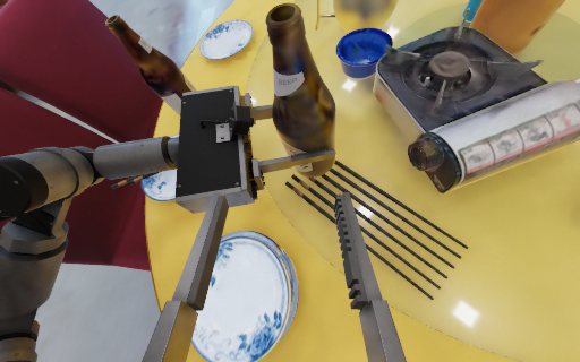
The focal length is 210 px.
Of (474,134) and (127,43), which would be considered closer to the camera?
(474,134)

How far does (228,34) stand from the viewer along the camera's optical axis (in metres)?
0.640

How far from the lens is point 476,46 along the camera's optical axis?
32.4 cm

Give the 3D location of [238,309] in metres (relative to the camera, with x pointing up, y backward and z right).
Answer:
(-0.188, -0.309, -0.075)

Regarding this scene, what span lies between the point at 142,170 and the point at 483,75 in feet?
1.622

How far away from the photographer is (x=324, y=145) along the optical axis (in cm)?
25.7

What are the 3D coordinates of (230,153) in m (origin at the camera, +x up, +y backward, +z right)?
(0.032, -0.244, -0.069)

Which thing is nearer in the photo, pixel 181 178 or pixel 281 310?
pixel 181 178

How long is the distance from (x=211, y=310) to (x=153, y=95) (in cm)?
100.9

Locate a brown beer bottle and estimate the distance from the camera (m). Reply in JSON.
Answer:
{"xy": [304, 106], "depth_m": 0.204}

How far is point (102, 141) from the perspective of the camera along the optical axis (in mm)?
749

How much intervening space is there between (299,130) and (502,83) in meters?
0.302

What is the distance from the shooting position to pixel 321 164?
11.62 inches

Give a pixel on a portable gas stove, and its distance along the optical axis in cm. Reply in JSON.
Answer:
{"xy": [487, 97], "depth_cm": 28.8}

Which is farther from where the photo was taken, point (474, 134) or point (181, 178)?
point (474, 134)

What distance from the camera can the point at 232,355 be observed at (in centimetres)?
28.1

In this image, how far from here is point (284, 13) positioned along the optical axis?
0.522 ft

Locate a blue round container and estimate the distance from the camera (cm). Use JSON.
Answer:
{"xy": [367, 53], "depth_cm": 44.8}

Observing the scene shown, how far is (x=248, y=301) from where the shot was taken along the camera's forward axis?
0.310 m

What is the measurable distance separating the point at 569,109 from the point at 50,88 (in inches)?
45.09
